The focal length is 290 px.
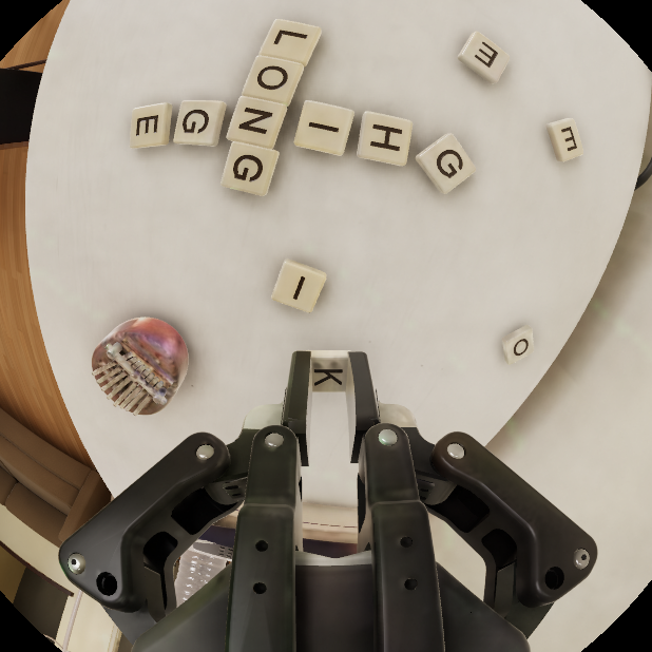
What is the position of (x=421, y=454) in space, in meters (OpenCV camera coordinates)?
(0.027, 0.035, 0.071)

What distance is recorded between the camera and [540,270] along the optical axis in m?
0.119

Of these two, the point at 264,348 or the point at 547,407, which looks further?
the point at 547,407

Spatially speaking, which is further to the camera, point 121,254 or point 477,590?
point 477,590

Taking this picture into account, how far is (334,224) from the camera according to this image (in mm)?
112

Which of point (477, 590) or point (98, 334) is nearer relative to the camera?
point (98, 334)

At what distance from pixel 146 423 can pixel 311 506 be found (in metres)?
0.159

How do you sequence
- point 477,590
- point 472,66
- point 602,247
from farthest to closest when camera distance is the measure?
point 477,590
point 602,247
point 472,66

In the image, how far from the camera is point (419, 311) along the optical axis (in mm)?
132

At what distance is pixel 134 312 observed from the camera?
0.133m

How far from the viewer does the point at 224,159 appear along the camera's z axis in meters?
0.098

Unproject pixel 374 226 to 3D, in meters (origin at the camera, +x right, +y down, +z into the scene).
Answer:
(0.020, -0.041, 0.112)

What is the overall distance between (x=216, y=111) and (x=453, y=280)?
125 millimetres

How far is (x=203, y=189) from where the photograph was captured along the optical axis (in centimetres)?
10.4

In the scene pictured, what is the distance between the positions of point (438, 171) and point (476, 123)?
32mm

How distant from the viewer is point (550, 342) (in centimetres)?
14.1

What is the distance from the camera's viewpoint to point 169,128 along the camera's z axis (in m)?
0.087

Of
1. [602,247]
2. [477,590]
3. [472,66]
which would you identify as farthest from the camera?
[477,590]

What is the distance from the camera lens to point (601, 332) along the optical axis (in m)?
0.156

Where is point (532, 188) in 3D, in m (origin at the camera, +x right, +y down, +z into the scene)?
(0.096, -0.064, 0.099)

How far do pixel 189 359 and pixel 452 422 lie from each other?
16.9 cm

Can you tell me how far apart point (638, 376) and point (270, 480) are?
24.1cm
